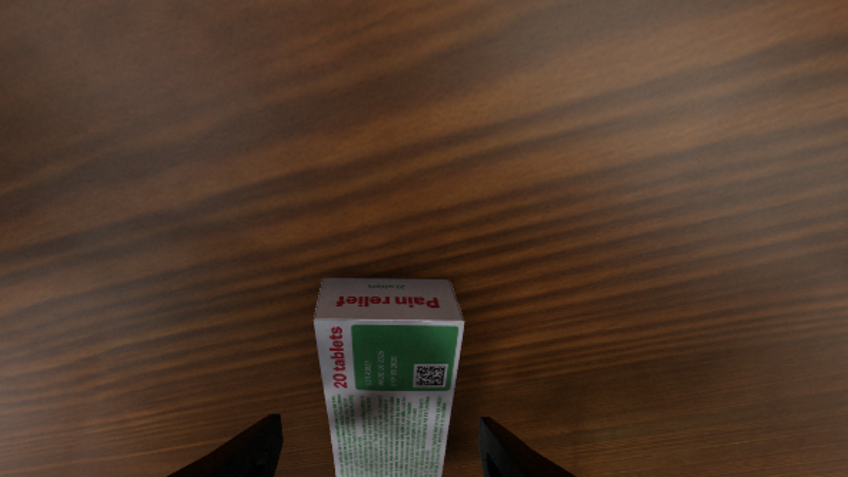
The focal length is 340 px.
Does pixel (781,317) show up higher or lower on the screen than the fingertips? higher
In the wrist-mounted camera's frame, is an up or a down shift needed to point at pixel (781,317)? up
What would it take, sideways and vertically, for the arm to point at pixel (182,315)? left 8.2 centimeters / up 4.6 centimeters
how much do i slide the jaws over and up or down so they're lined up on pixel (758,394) right 18.0 centimeters / up 0.2 centimeters
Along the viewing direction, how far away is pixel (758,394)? 16.2 centimeters
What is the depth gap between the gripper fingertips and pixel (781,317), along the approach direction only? 0.8 centimeters
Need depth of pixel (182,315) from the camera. 14.3 centimeters
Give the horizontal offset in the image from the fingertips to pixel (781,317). right 16.3 centimeters
